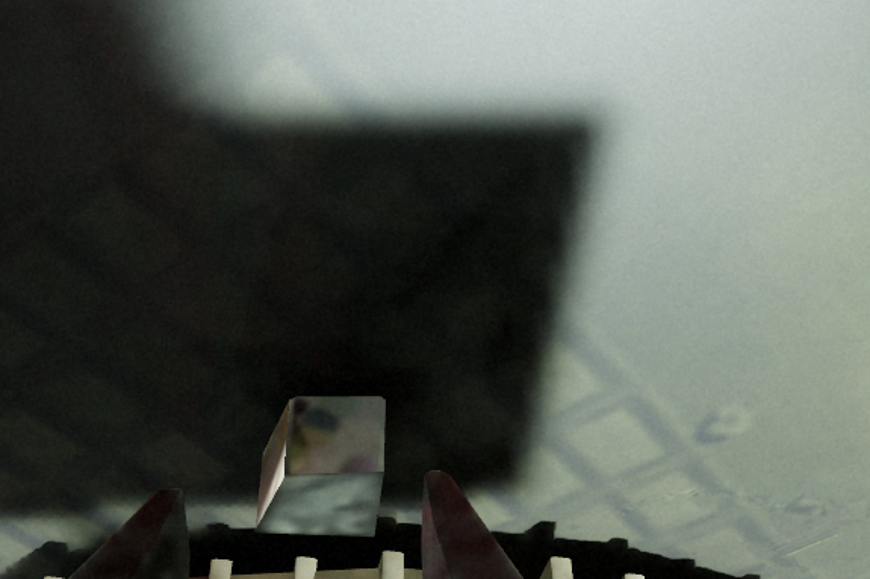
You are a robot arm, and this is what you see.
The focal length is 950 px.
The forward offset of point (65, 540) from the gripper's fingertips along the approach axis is 0.023 meters.
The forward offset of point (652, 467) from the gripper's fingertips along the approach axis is 0.019 meters.
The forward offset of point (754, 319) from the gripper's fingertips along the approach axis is 0.012 meters.
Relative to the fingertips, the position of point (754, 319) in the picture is higher.
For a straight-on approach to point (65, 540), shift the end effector 0.043 meters left and 0.028 meters down.
